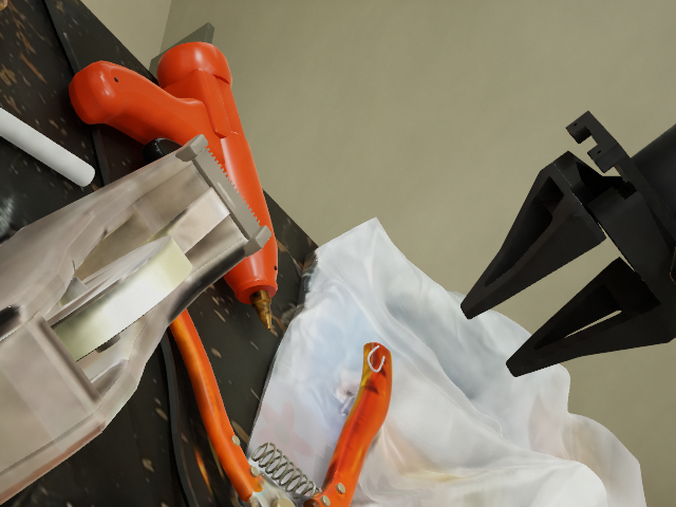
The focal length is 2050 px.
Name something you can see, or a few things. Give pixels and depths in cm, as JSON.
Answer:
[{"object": "white glue stick", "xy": [31, 142], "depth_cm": 90.1}, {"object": "grey tape dispenser", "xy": [72, 304], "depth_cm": 73.2}, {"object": "black cord", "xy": [167, 359], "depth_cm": 91.4}, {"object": "orange pruning shears", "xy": [330, 493], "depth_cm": 93.2}]

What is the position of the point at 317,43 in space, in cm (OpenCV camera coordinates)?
(-2.4, -24.5, 239.6)

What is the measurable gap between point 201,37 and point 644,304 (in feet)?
5.714

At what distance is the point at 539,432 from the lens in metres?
1.156

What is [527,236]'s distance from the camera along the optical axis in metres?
0.950

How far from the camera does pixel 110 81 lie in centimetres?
94.2

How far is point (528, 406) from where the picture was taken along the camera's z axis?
1.151 meters

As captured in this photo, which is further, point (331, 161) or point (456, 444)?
point (331, 161)

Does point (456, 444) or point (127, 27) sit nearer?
point (456, 444)

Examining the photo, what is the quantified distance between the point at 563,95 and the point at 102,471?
1.174 meters

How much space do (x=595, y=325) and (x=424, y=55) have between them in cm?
128.3

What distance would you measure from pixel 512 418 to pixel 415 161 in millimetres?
925

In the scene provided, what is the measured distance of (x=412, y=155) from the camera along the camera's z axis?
2.061m

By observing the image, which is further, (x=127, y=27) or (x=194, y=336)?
(x=127, y=27)

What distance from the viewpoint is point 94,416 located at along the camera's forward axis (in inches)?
26.36

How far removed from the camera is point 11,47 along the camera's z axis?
94.3 cm

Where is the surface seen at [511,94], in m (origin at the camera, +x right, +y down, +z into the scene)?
(0.170, -0.156, 2.014)

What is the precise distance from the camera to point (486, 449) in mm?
1069
